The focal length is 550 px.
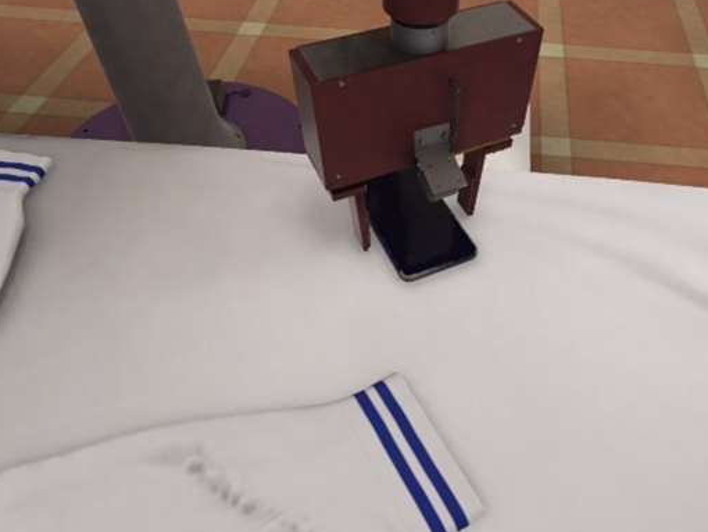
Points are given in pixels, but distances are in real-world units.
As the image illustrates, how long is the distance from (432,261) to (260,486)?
0.22m

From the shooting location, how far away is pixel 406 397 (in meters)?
0.38

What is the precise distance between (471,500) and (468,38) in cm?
29.3

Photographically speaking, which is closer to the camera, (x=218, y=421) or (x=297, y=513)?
(x=297, y=513)

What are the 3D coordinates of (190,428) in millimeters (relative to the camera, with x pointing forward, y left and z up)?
(379, 108, -110)

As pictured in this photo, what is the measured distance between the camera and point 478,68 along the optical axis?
1.186ft

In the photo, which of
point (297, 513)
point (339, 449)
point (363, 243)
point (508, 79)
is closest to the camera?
point (297, 513)

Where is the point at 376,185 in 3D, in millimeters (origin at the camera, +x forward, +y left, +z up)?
(520, -23, 75)

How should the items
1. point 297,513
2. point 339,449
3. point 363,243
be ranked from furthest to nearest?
point 363,243, point 339,449, point 297,513

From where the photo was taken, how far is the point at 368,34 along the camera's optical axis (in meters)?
0.36

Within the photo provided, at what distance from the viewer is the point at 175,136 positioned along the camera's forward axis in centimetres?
111.9

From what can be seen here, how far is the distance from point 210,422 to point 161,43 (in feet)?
2.68

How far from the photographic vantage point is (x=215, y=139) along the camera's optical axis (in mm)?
1181

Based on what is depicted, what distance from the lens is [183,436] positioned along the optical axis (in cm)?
37.4

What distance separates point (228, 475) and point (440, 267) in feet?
0.74

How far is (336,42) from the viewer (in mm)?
357

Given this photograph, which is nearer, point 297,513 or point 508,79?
point 297,513

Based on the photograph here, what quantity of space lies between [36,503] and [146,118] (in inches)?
34.03

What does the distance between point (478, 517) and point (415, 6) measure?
1.008 ft

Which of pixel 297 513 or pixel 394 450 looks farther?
pixel 394 450

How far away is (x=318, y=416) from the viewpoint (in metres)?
0.38

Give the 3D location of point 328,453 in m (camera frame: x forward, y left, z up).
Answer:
(0.352, 0.016, -0.121)

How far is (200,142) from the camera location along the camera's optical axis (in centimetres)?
115.2
